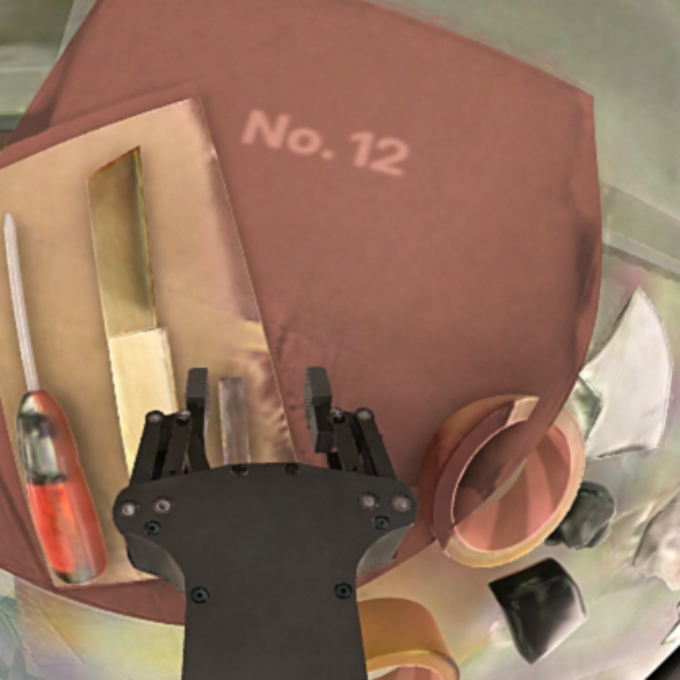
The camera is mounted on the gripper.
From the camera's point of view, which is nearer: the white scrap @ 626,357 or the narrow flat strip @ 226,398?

The narrow flat strip

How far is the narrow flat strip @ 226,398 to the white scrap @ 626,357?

272 mm

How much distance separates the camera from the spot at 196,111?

200 mm

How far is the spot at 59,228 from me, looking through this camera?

193 mm

